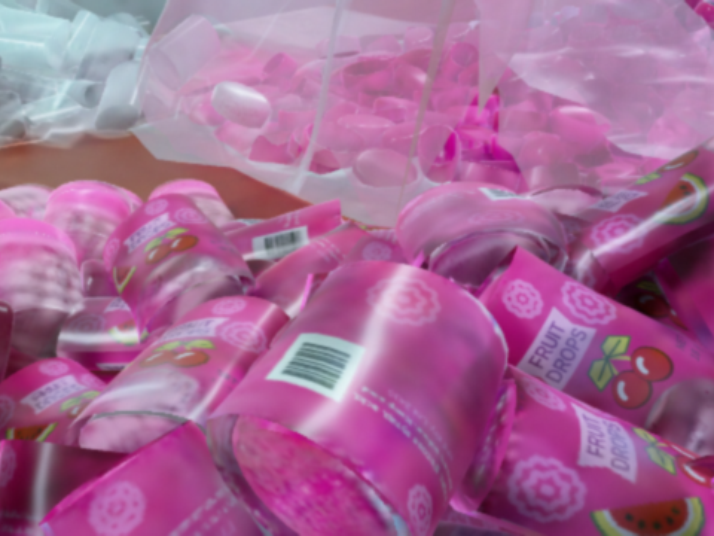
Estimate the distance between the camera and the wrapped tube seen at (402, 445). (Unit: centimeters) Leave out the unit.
17.1
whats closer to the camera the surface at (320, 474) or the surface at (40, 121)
surface at (320, 474)
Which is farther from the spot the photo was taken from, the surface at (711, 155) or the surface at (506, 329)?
surface at (711, 155)
